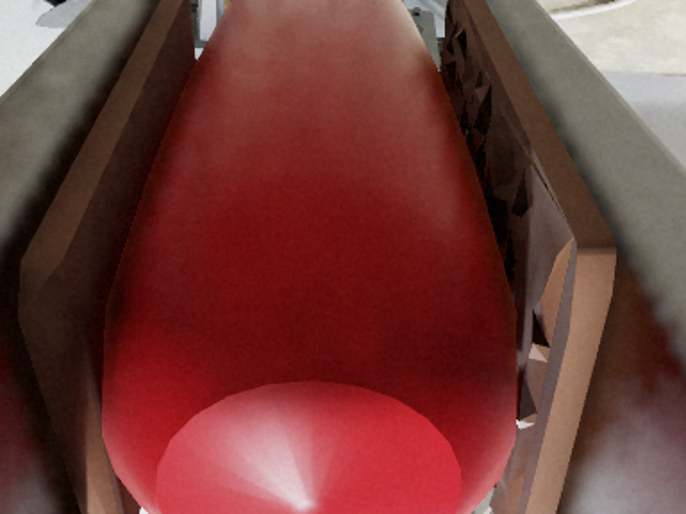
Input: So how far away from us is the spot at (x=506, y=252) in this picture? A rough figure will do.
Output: The spot at (x=506, y=252) lies at roughly 5 cm from the camera.
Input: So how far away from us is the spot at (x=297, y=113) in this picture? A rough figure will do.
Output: The spot at (x=297, y=113) lies at roughly 5 cm from the camera.
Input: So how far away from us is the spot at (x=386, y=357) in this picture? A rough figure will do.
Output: The spot at (x=386, y=357) lies at roughly 4 cm from the camera.
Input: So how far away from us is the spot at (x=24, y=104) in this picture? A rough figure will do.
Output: The spot at (x=24, y=104) lies at roughly 5 cm from the camera.
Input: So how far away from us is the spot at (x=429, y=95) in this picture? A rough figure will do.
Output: The spot at (x=429, y=95) lies at roughly 6 cm from the camera.
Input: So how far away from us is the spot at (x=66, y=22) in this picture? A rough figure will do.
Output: The spot at (x=66, y=22) lies at roughly 64 cm from the camera.
